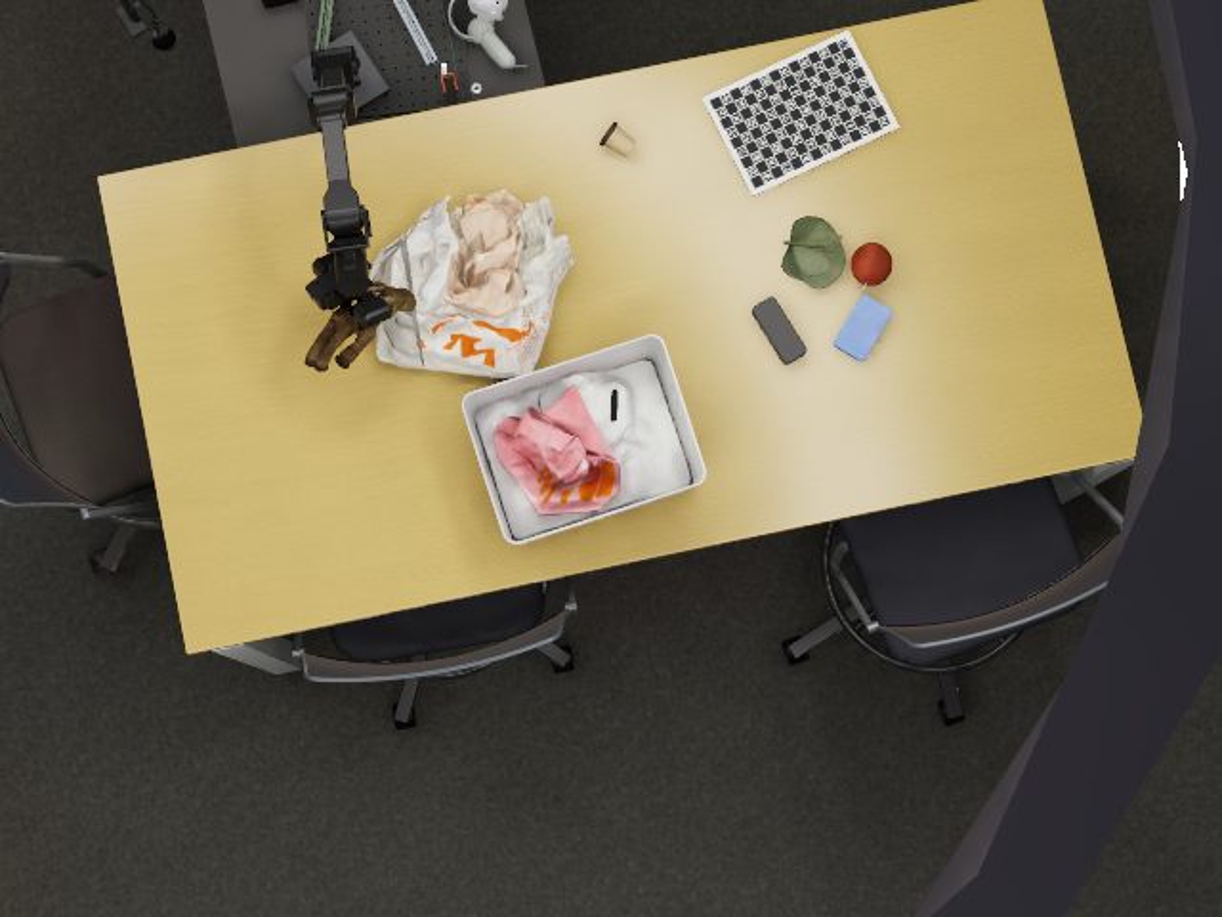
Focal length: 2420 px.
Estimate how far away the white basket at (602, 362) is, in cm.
453.3
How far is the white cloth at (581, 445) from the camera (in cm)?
452.9
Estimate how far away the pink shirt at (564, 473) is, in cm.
440.9
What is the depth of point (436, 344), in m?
4.464
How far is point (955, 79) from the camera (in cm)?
461.5
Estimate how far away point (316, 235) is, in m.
4.556
